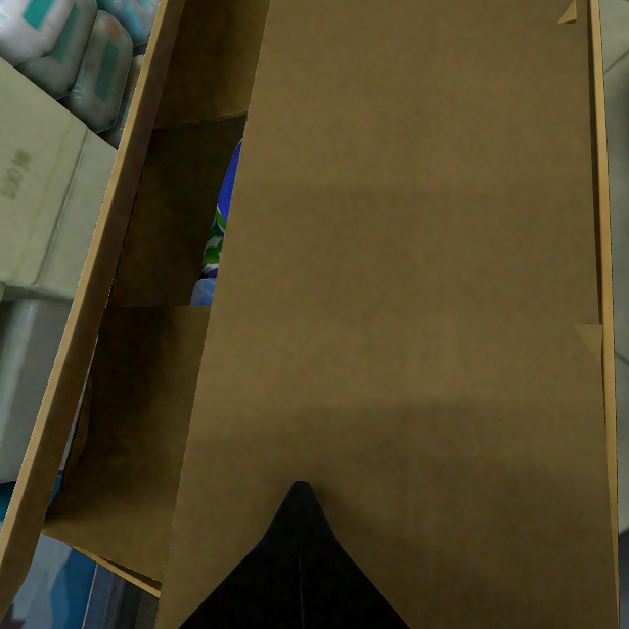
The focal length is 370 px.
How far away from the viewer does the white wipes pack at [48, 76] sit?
Somewhere near 296 mm.

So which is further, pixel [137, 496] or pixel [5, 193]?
The farther one is pixel [5, 193].

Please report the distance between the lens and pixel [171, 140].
Pixel [171, 140] sits about 276 mm away.

